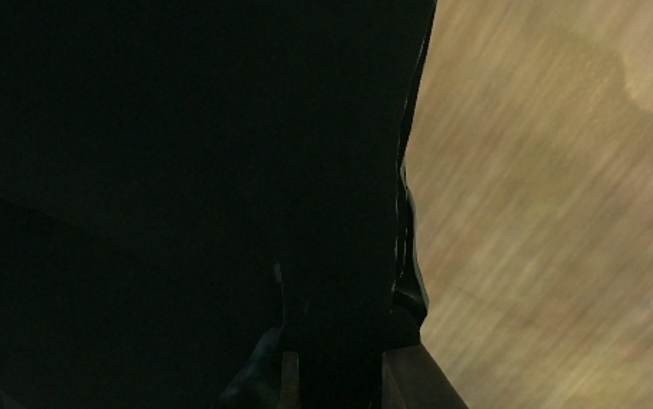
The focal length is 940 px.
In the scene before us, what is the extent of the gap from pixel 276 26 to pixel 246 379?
4.5cm

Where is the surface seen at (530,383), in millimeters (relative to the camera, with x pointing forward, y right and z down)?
(297, 65, 57)

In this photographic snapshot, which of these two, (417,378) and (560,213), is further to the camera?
(560,213)

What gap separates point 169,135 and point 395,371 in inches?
1.79

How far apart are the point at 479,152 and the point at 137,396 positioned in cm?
11.1

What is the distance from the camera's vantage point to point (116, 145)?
13.9cm

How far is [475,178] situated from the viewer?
0.246 m

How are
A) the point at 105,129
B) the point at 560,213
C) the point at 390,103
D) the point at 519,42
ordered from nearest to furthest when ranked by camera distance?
the point at 390,103, the point at 105,129, the point at 519,42, the point at 560,213

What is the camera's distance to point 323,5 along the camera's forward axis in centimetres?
11.3

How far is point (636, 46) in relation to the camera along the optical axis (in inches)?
8.49

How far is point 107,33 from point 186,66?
12 millimetres

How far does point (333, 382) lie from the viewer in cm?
13.4

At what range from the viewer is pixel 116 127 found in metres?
0.136

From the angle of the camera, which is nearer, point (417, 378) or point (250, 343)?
point (417, 378)

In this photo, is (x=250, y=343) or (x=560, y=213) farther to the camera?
(x=560, y=213)

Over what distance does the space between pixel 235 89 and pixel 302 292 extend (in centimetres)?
3.0

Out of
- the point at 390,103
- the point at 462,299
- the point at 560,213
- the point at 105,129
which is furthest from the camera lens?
the point at 462,299

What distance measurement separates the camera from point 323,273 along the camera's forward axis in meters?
0.129

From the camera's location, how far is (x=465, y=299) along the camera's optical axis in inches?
10.88

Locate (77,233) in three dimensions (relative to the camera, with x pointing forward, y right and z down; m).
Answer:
(0.166, -0.044, 0.005)

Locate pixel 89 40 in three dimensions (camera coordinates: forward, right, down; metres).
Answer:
(0.128, -0.032, -0.022)

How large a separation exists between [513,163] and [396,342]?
0.381 feet

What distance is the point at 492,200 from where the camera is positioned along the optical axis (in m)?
0.251
